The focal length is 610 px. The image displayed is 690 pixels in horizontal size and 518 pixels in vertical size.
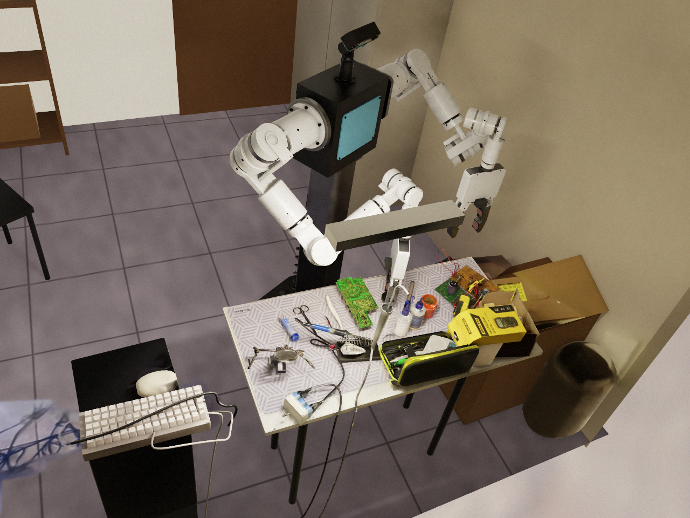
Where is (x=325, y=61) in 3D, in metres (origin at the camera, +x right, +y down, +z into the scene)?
(-0.116, -1.162, 3.576)

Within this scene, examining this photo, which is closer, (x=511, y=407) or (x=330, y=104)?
(x=330, y=104)

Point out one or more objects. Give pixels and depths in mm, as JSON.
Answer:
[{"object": "white computer mouse", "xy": [145, 385], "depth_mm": 1693}, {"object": "yellow multimeter carton", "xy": [492, 327], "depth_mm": 1897}, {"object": "green circuit board", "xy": [358, 297], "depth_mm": 2120}, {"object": "open cylindrical container", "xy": [588, 375], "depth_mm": 2497}]

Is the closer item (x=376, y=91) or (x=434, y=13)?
(x=376, y=91)

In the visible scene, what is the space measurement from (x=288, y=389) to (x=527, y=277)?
3.854 feet

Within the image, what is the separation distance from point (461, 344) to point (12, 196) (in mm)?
2200

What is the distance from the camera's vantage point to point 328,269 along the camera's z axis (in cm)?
247.4

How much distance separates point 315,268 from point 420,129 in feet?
4.808

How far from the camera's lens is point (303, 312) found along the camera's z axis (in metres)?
2.085

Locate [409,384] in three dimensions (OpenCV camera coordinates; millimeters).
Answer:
(200, 389, 1881)

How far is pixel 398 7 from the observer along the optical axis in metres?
2.953

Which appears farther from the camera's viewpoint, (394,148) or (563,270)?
(394,148)

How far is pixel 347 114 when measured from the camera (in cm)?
193.6

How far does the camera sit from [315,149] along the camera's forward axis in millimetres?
1969

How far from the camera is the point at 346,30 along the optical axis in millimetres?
3245

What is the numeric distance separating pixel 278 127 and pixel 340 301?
663 millimetres

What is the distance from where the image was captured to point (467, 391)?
269.9 cm

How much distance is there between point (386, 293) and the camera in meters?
2.189
